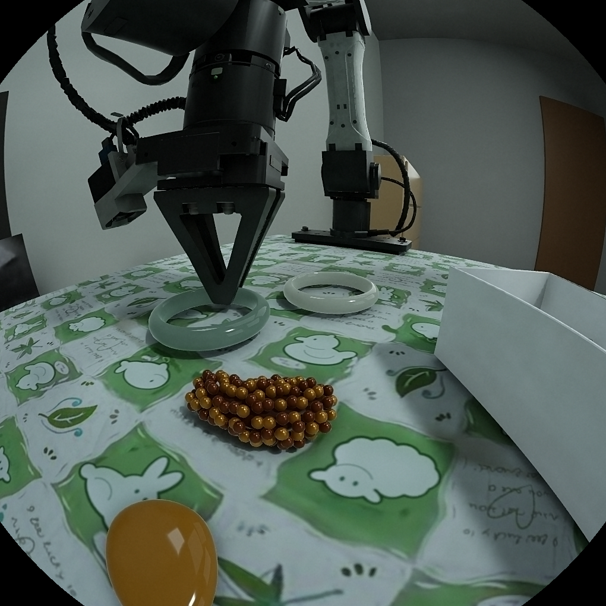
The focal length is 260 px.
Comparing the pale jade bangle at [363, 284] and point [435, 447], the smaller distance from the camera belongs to point [435, 447].
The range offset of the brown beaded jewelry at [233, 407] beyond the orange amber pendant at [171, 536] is 3.7 cm.
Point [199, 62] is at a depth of 9.0 cm.
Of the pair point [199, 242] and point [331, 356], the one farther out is point [199, 242].
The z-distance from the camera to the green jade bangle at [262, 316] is 13.1 cm.
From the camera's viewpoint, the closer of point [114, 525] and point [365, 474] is point [114, 525].
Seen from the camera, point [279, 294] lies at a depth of 19.7 cm.
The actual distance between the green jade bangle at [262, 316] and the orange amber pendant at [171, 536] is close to 10.7 cm.
